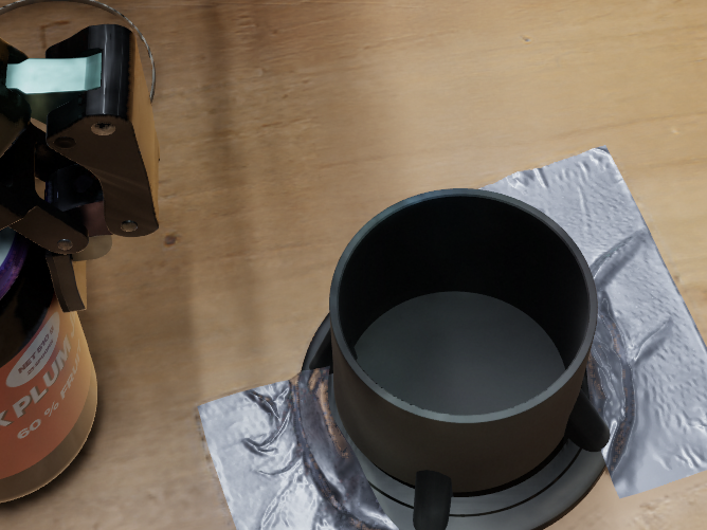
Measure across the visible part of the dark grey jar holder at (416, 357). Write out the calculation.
Real size ≈ 16.6 cm
Opposite edges: (212, 461), (678, 290)
Size in pixels = √((678 − 212)² + (461 − 290)²) = 496 px
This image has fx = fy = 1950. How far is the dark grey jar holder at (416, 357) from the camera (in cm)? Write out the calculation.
Distance = focal length × real size ÷ size in pixels = 1950 × 16.6 ÷ 496 = 65.3 cm
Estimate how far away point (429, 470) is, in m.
0.600
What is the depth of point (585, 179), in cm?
67.8
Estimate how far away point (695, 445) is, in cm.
62.8
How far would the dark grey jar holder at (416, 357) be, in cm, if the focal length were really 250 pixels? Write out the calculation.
Distance = focal length × real size ÷ size in pixels = 250 × 16.6 ÷ 496 = 8.4 cm
